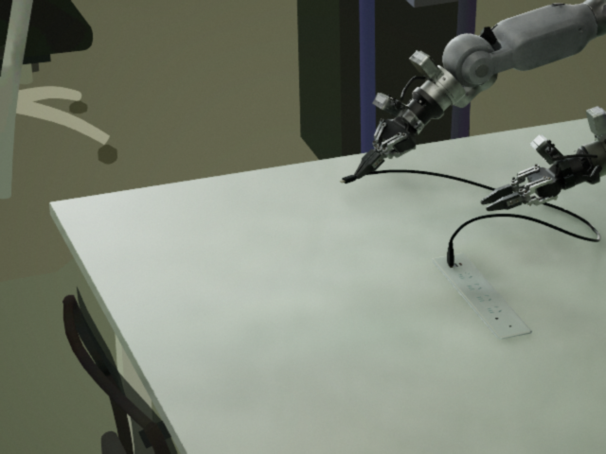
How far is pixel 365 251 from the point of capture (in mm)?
3855

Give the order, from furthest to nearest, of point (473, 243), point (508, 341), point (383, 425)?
point (473, 243) > point (508, 341) > point (383, 425)

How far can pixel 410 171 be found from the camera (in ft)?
13.257

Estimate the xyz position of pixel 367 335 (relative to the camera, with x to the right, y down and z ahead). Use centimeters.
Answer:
(10.6, 17.7, 359.4)

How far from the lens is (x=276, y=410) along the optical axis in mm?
3393

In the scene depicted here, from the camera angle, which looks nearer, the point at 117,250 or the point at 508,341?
the point at 508,341

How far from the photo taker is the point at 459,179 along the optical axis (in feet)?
13.262

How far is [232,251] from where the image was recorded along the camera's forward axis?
3.865m

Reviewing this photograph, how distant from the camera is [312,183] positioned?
4.096 metres

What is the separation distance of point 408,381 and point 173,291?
1.611ft

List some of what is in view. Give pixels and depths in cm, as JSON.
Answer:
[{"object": "white socket panel", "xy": [488, 301], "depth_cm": 368.0}]

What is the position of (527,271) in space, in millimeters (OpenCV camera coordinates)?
(385, 77, 3776)

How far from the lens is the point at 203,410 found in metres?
3.400

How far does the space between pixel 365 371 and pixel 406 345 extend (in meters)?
0.103

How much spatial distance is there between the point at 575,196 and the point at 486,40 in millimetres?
332

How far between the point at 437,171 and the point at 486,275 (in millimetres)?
415

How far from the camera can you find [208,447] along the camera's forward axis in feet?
10.841

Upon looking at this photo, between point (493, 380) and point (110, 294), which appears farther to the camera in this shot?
point (110, 294)
